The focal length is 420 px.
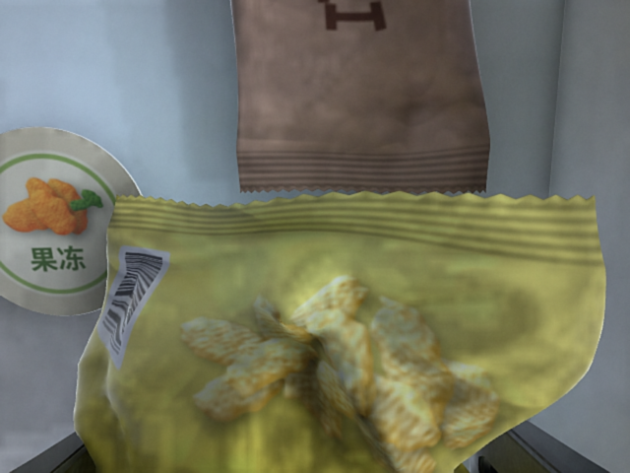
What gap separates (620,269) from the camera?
10.8cm

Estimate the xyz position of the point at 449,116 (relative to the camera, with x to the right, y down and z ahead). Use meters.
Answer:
(0.031, -0.028, 0.097)

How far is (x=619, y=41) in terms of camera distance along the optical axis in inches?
4.03

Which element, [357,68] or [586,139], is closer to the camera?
[357,68]

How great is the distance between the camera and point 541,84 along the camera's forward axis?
0.414 ft

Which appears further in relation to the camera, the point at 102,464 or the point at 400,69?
the point at 400,69

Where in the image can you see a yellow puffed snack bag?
(336, 316)

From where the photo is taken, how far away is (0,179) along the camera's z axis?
10.0 cm

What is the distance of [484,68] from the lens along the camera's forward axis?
0.407 feet

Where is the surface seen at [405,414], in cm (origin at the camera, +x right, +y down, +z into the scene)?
(0.9, 1.9, 4.4)

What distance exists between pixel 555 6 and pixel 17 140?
14.7cm

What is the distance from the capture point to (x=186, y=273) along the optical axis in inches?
2.84

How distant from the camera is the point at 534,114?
12.8cm

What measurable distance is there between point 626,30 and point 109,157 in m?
0.126

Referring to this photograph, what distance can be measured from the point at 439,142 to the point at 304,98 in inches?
1.33

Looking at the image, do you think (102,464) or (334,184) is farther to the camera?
(334,184)

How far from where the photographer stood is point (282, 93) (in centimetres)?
9.9

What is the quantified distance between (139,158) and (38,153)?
30 millimetres
